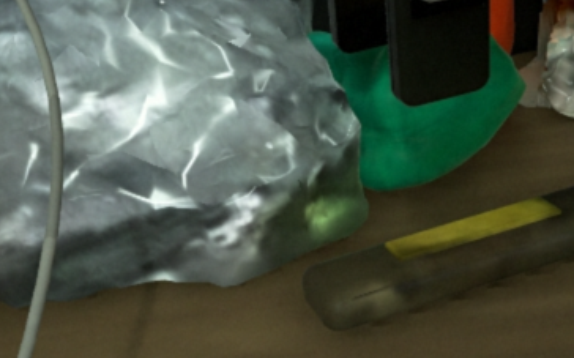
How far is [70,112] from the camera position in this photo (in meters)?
0.274

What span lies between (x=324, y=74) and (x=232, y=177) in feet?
0.140

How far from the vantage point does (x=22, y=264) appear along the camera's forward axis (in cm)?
28.1

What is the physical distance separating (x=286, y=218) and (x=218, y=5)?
0.066 metres

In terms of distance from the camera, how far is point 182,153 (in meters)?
0.271

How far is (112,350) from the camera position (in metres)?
0.264

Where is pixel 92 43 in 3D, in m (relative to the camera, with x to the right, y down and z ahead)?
(-0.055, -0.039, 0.278)

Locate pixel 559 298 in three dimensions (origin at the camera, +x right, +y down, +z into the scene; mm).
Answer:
(71, 31, 259)

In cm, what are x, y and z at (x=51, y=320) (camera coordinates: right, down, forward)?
(-6.6, 4.0, 27.8)

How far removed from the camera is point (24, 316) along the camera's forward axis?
0.282m

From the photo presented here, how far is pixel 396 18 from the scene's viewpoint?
8.20 inches

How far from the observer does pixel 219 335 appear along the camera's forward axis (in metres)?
0.264

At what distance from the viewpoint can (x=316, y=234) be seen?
0.286 metres

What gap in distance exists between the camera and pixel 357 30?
250 millimetres
